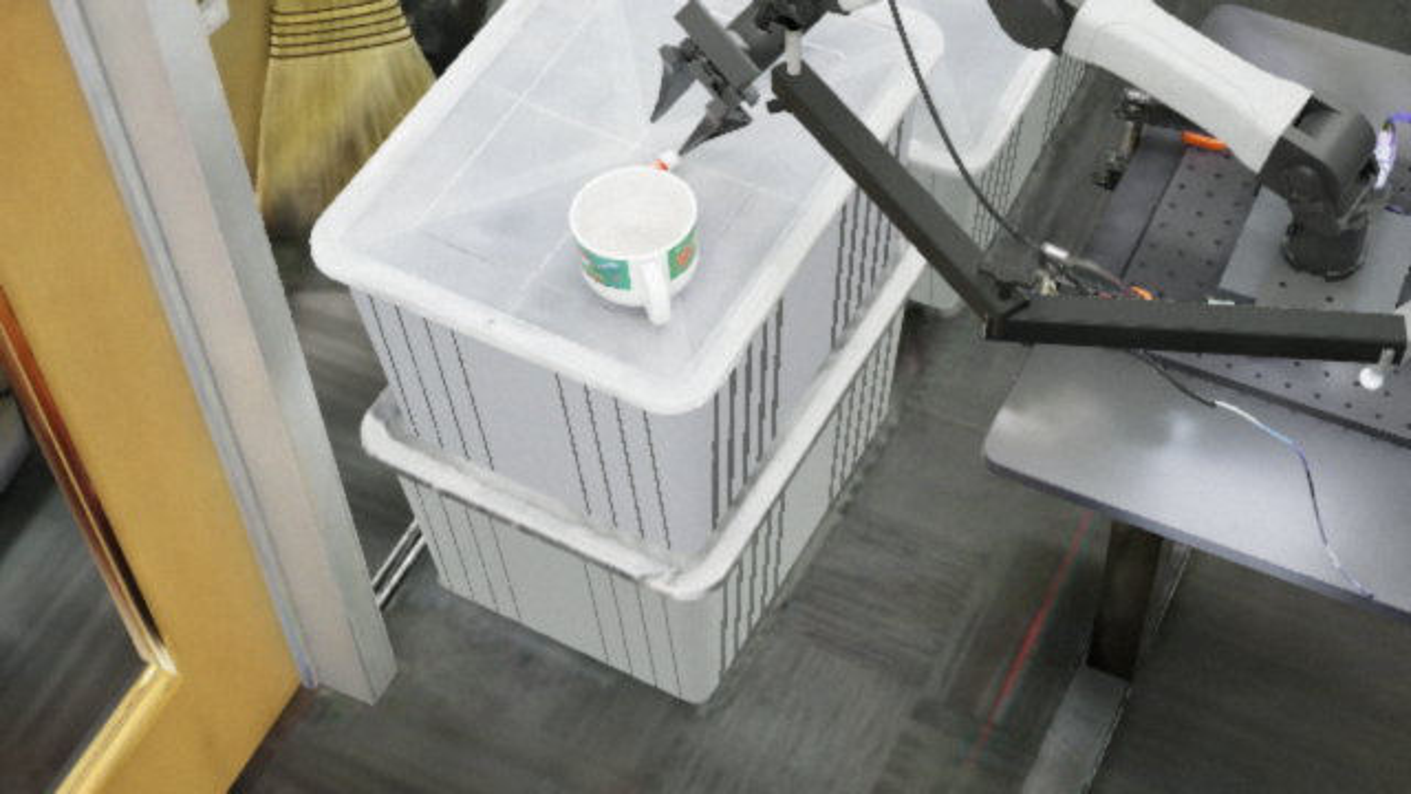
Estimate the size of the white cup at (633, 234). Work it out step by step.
Real size ≈ 13.4 cm
Endpoints: (601, 297), (667, 172)
Size in pixels = √((667 - 601)² + (297 - 172)²) = 141 px
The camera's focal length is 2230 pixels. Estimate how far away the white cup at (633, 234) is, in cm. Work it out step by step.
Depth = focal length × real size / size in pixels = 2230 × 13.4 / 141 = 211.9 cm
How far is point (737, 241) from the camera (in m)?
2.17
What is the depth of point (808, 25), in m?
2.10
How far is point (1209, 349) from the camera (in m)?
1.33
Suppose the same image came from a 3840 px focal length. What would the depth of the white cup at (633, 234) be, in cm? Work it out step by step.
Depth = focal length × real size / size in pixels = 3840 × 13.4 / 141 = 364.9 cm
